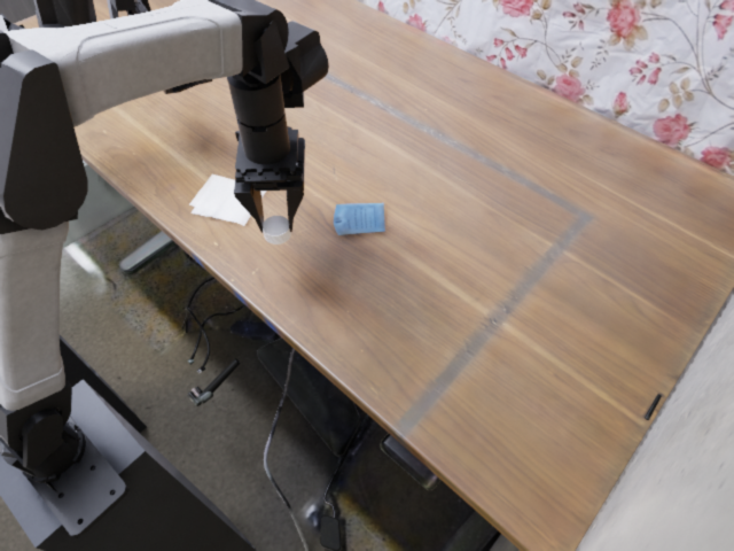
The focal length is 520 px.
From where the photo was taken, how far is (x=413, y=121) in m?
0.988

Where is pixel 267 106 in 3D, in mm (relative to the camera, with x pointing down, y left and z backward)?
(-185, 109, -567)

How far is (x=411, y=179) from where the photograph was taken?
896 millimetres

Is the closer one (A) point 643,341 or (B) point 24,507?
(B) point 24,507

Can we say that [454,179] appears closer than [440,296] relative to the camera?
No

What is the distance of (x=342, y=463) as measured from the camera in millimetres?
1463

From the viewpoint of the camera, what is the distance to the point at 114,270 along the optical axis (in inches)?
73.04

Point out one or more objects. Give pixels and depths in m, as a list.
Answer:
- blue flat rectangle [354,214]: 0.843 m

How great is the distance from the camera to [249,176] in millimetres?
626

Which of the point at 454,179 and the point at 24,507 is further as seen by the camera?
the point at 454,179

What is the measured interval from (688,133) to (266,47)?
2.593 ft

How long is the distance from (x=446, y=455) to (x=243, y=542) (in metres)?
0.751

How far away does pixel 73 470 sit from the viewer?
0.596 metres

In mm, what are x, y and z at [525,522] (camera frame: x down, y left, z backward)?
(277, -178, -580)

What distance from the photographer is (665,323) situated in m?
0.732

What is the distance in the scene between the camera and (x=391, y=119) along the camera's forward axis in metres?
0.990

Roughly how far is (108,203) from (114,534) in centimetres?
153.2

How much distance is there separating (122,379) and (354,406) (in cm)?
73.5
